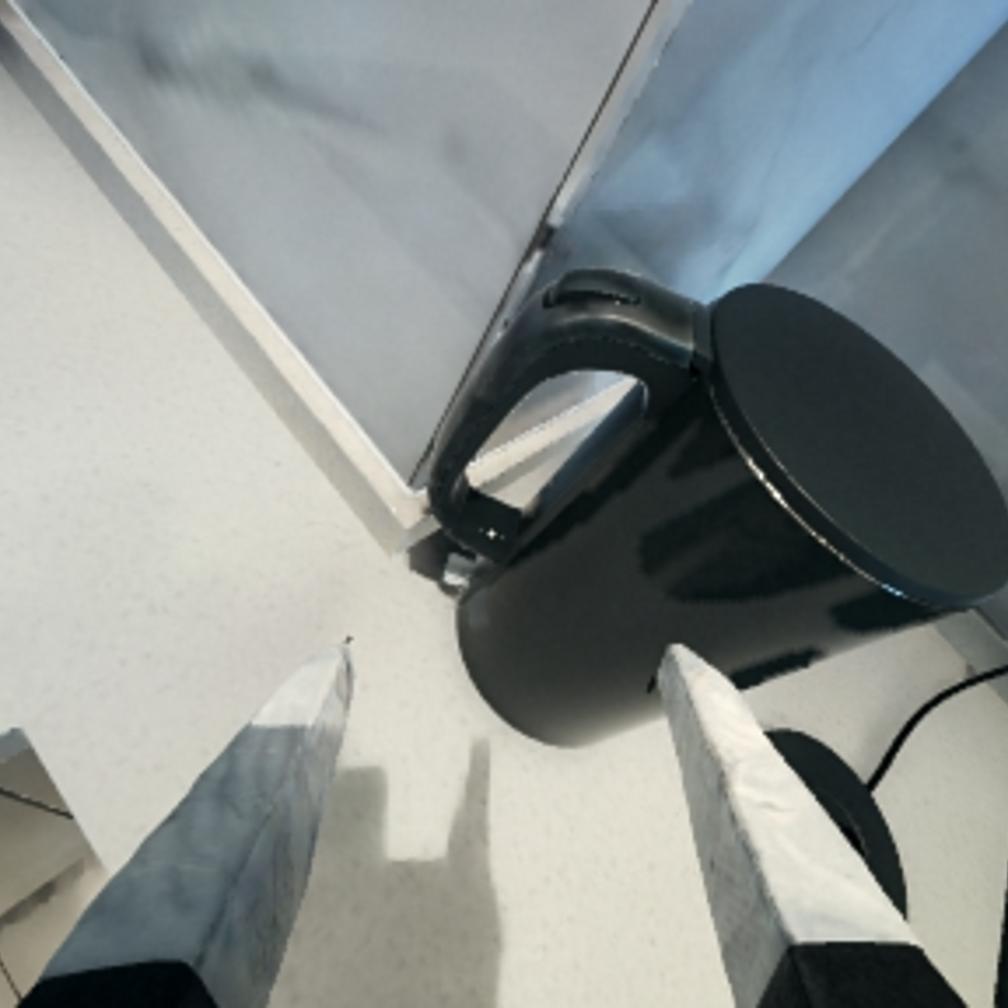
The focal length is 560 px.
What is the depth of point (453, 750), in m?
0.295
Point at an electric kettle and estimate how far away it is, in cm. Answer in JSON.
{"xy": [726, 509], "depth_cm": 16.4}
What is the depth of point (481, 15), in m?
0.171
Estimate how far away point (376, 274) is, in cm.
25.7
